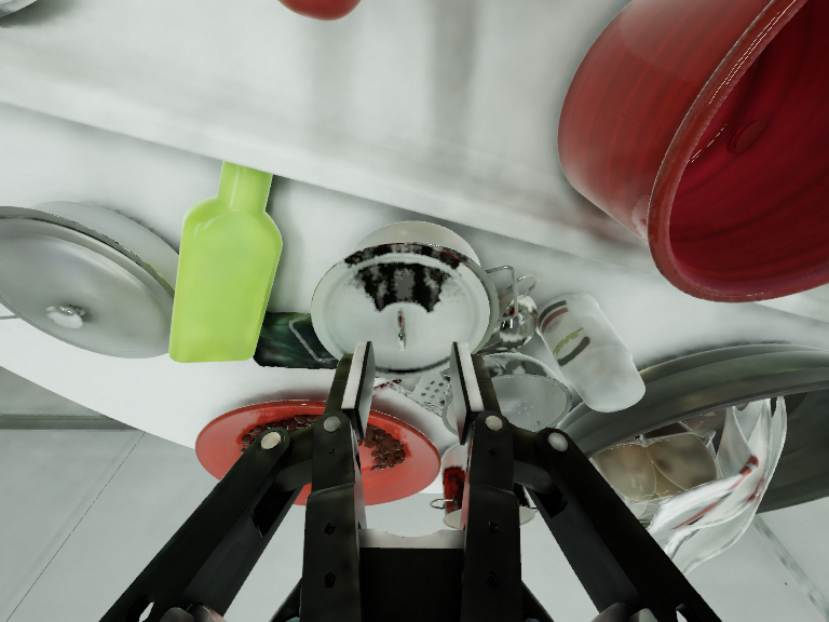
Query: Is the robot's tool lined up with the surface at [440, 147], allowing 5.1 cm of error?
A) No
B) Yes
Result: A) No
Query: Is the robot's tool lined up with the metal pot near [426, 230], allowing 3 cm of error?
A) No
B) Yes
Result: A) No
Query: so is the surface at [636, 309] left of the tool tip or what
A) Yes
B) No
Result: B) No
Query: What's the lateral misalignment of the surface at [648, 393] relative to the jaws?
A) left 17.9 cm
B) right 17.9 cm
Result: B) right 17.9 cm
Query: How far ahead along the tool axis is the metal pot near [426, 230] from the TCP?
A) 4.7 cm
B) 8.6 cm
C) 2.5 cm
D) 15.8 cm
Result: A) 4.7 cm
